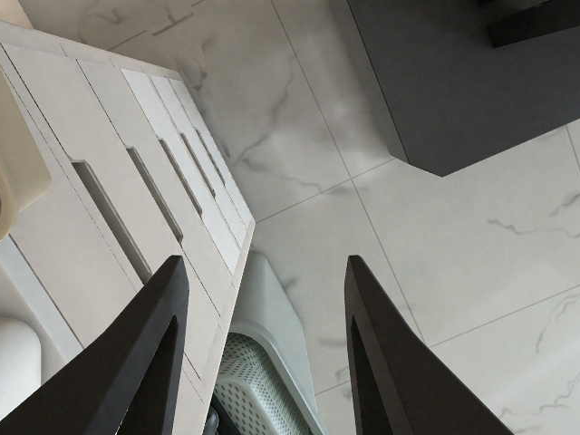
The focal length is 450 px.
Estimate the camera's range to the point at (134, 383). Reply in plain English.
The point at (134, 383) appears at a camera distance of 3.3 inches.
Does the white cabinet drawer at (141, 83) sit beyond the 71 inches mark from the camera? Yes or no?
no
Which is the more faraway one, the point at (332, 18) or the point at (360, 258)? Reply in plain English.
Comparing the point at (360, 258) and the point at (332, 18), the more distant object is the point at (332, 18).
